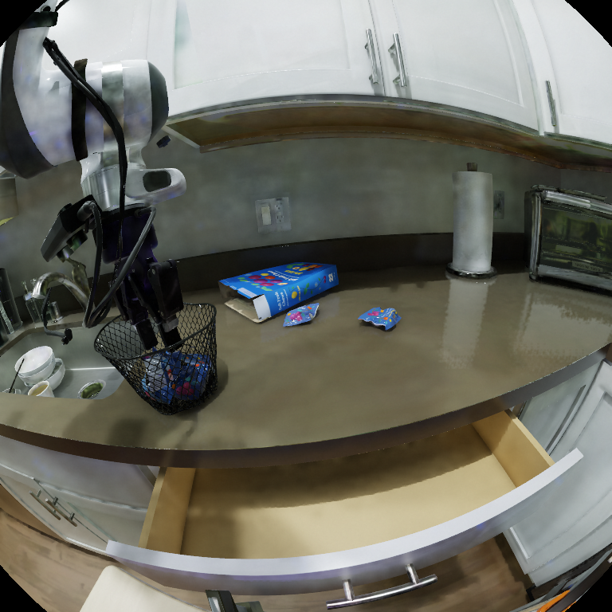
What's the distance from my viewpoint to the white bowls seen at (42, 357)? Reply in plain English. The photo places the white bowls seen at (42, 357) at a depth of 64.5 cm.
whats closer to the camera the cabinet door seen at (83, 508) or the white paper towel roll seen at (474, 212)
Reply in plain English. Between the cabinet door seen at (83, 508) and the white paper towel roll seen at (474, 212), the one more in the foreground is the cabinet door.
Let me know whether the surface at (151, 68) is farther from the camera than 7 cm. Yes
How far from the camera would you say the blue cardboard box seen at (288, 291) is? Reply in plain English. From the lens, the blue cardboard box seen at (288, 291) is about 59.9 cm away.
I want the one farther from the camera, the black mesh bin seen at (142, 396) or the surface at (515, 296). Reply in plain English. Of the two, the black mesh bin seen at (142, 396) and the surface at (515, 296), the farther is the surface at (515, 296).
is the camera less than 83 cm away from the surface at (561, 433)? Yes
